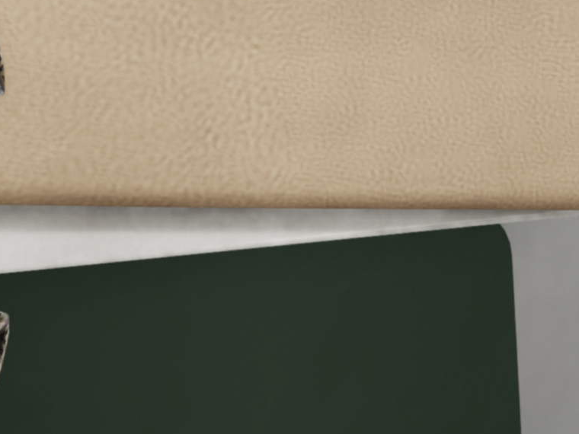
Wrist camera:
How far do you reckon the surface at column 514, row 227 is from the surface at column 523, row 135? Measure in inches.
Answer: About 36.7 in.
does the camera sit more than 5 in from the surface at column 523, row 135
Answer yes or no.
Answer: Yes.
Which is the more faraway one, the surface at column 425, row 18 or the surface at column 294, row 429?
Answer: The surface at column 294, row 429 is deeper.
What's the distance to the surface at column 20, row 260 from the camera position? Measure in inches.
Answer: I'd estimate 10.2 in.
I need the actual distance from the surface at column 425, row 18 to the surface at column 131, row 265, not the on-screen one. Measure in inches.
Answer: Roughly 19.2 in in a straight line.
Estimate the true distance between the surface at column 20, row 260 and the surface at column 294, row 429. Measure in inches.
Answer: Estimated: 21.5 in.
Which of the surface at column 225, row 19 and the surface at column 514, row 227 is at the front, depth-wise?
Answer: The surface at column 225, row 19 is closer.
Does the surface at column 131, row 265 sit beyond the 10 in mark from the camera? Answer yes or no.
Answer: Yes.
